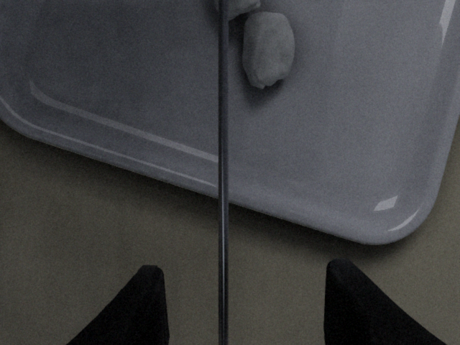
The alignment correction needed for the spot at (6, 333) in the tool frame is 90 mm to the left and 53 mm down.
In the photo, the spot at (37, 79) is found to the left of the gripper.
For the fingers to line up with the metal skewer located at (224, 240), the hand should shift 5 mm to the left.
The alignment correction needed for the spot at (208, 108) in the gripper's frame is 13 mm to the left and 24 mm up.
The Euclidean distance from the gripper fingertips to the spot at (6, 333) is 114 mm.
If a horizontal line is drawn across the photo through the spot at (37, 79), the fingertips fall below it.
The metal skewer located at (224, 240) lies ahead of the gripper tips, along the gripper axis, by 5 mm.
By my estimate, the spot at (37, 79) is 184 mm from the camera.
